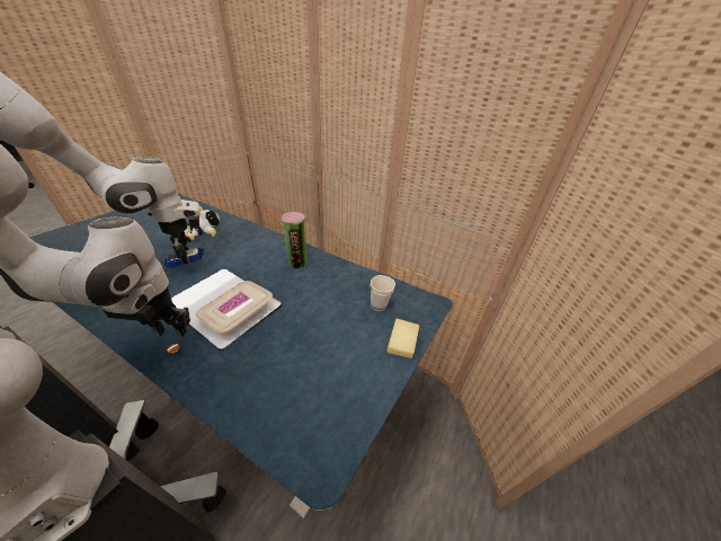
Operator: Let me check the distance from the spot at (381, 453) to the green chips can at (292, 231). [millimeters] Don't use digits.
Robot: One thousand forty-two millimetres.
Operator: How far does the camera sit from the yellow block at (404, 340) in millimeters? Don't use digits.
Robot: Eight hundred twenty-four millimetres.
Operator: How far into the scene is the pink patterned rectangle at (239, 303), counting from the camera in millimeters? Don't use digits.
Robot: Eight hundred fifty-seven millimetres.
Operator: Next, the distance between the spot at (134, 32) and the yellow block at (404, 340). [millimeters] Don't use digits.
Robot: One thousand seven hundred twenty-one millimetres.
Operator: The spot at (19, 1) is how far from the camera in millimeters? Don't use digits.
Robot: One thousand eighty-two millimetres.
Operator: Distance of the green chips can at (292, 231) from the lens in millimeters? Don't use digits.
Robot: Nine hundred seventy-eight millimetres.
Operator: Tell me: the spot at (134, 32) or the spot at (172, 239), which is nearer the camera?
Robot: The spot at (172, 239).
Operator: Give the depth of the spot at (381, 453) relative to the camera. [millimeters] Don't use digits.
Robot: One thousand two hundred fifty-nine millimetres.
